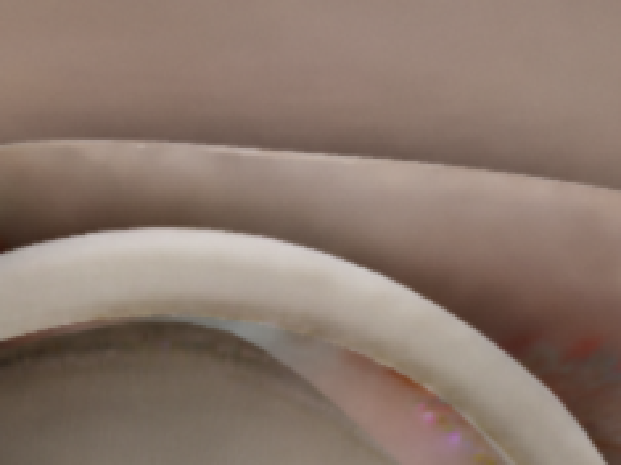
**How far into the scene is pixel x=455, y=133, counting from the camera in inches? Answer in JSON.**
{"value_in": 4.7}

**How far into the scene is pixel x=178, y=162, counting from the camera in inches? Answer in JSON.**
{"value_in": 3.8}

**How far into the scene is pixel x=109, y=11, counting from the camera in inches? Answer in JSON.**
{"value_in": 4.3}

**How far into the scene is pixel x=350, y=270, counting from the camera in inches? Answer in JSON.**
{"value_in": 4.0}

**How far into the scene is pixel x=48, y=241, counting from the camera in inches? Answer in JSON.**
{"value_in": 3.8}

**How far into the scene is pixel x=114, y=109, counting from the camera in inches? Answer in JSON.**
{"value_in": 4.4}

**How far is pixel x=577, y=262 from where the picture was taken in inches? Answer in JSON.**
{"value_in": 4.0}

